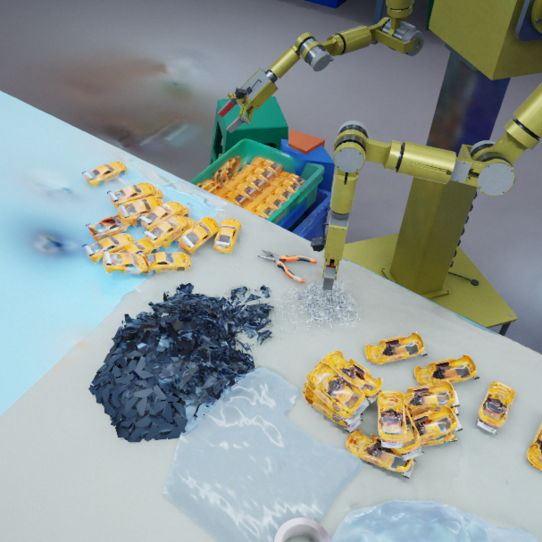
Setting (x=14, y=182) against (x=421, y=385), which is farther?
(x=14, y=182)

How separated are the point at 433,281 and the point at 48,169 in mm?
1285

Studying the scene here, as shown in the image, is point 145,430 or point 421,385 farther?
point 421,385

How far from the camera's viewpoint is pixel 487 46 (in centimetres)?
150.6

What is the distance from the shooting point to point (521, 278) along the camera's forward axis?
2.690 meters

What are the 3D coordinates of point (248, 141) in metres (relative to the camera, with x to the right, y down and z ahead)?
(-0.085, -0.492, 2.411)

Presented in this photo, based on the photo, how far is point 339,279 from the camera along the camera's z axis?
1.640m

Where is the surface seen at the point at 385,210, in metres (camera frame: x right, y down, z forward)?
(0.528, -0.282, 2.966)

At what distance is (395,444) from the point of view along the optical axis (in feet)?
4.028

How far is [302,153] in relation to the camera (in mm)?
2356

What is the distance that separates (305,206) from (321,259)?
2.220 feet

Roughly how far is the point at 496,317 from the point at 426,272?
28.3 cm

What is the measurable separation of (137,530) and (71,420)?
280 millimetres

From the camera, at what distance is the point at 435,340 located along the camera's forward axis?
1.513m

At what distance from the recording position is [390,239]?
7.820ft

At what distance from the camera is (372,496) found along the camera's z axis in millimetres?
1228

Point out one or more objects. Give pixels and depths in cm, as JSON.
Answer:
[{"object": "translucent bag", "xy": [230, 465], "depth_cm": 122.8}, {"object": "toy car shell", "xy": [115, 166], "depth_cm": 190.1}]

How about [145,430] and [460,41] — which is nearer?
[145,430]
